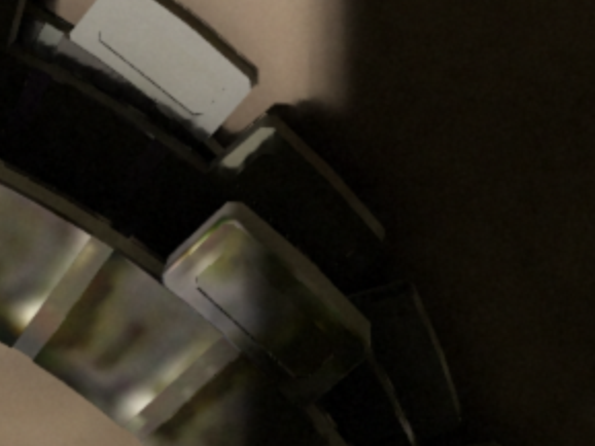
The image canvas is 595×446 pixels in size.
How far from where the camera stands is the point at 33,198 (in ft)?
0.287

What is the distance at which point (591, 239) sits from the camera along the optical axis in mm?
113

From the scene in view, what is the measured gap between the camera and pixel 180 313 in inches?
3.51

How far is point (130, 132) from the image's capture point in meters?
0.107

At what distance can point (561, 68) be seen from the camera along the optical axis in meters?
0.108

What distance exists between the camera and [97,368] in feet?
0.299

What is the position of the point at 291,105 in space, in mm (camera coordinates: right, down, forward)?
(0, -9, 111)

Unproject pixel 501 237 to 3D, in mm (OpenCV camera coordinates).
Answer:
(15, 1, 114)

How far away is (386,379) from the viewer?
115mm

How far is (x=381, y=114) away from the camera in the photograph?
111mm

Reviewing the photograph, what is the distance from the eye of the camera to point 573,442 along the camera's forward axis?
0.395ft

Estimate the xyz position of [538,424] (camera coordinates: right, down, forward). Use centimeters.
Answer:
(1.9, 1.6, 12.0)
